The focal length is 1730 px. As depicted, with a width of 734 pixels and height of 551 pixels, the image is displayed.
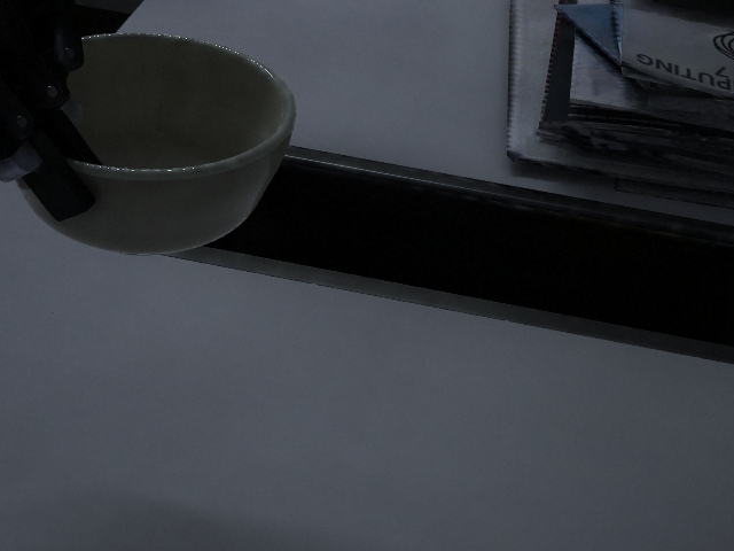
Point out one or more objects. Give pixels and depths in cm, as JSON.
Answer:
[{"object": "sky blue booklet", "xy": [598, 14], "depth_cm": 119.8}]

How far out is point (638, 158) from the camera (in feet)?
3.716

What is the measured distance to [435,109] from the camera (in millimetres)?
1190

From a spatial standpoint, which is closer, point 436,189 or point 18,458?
point 18,458

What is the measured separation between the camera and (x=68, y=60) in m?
0.692

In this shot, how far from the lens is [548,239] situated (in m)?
1.094

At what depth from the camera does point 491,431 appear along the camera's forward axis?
865mm

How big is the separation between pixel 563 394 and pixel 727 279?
0.749ft

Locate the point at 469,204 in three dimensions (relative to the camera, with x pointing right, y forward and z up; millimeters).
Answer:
(65, 1093, 45)

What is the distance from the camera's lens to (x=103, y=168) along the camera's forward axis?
686 millimetres

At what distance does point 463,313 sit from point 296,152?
205mm

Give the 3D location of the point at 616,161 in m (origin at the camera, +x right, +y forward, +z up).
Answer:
(0.163, 1.130, 0.075)

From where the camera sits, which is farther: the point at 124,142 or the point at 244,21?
the point at 244,21

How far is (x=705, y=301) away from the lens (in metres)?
1.094

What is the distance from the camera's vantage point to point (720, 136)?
3.553ft

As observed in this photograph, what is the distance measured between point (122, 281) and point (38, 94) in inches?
11.06

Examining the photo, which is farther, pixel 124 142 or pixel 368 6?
pixel 368 6

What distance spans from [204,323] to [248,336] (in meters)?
0.026
